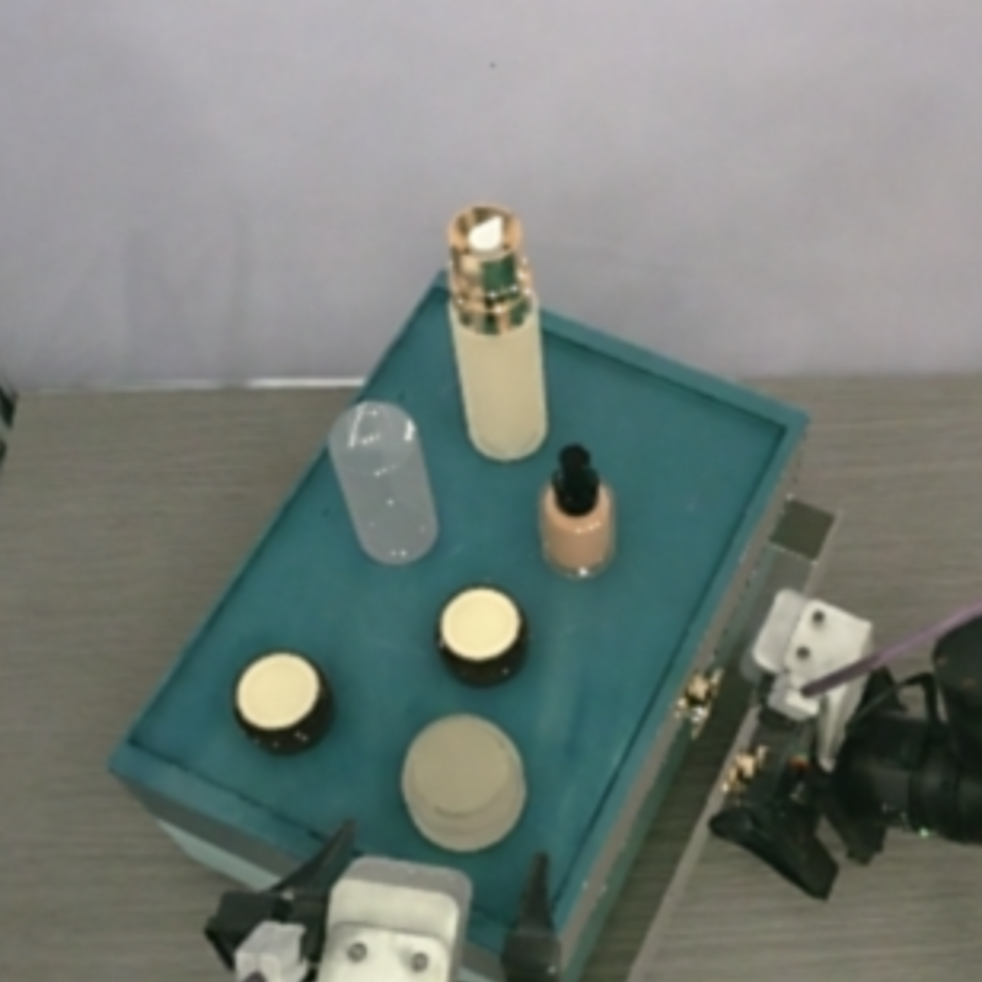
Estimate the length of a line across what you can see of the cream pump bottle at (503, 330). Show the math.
True size ≈ 4.0 cm
Endpoints: (453, 334), (538, 328)
Apparent size = √((538 − 453)² + (334 − 328)²) = 85 px
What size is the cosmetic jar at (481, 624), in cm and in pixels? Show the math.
True size ≈ 4.9 cm
Endpoints: (481, 587), (481, 688)
Apparent size = 688 − 587 = 101 px
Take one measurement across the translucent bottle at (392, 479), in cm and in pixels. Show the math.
True size ≈ 4.0 cm
Endpoints: (344, 496), (426, 468)
Apparent size = √((426 − 344)² + (496 − 468)²) = 87 px
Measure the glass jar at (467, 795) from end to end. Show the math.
True size ≈ 5.9 cm
Endpoints: (443, 719), (484, 844)
Apparent size = √((484 − 443)² + (844 − 719)²) = 132 px
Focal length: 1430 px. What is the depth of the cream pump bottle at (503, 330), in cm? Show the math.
Depth = focal length × true size ÷ apparent size = 1430 × 4.0 ÷ 85 = 67.3 cm
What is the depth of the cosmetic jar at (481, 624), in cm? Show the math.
Depth = focal length × true size ÷ apparent size = 1430 × 4.9 ÷ 101 = 69.4 cm
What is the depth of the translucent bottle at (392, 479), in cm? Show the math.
Depth = focal length × true size ÷ apparent size = 1430 × 4.0 ÷ 87 = 65.7 cm
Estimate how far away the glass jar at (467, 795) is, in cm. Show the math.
Depth = focal length × true size ÷ apparent size = 1430 × 5.9 ÷ 132 = 63.9 cm
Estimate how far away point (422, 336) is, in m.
0.804
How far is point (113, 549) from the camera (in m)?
0.909
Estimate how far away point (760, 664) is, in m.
0.659
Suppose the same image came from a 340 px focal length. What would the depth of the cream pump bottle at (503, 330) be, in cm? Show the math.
Depth = focal length × true size ÷ apparent size = 340 × 4.0 ÷ 85 = 16.0 cm
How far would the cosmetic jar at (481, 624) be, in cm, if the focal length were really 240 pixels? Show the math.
Depth = focal length × true size ÷ apparent size = 240 × 4.9 ÷ 101 = 11.6 cm
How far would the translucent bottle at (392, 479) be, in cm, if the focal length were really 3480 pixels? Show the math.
Depth = focal length × true size ÷ apparent size = 3480 × 4.0 ÷ 87 = 160.0 cm
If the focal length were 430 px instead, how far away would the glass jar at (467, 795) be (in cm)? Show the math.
Depth = focal length × true size ÷ apparent size = 430 × 5.9 ÷ 132 = 19.2 cm
